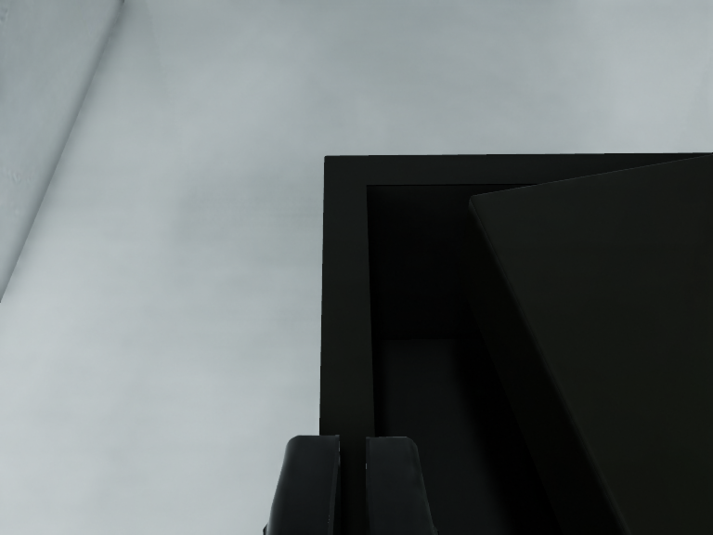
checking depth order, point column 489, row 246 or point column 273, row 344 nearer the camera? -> Point column 489, row 246.
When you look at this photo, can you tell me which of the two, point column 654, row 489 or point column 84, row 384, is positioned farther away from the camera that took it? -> Point column 84, row 384.
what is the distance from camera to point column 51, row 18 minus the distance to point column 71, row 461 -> 6.7 centimetres.
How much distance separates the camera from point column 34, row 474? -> 20.5 centimetres.
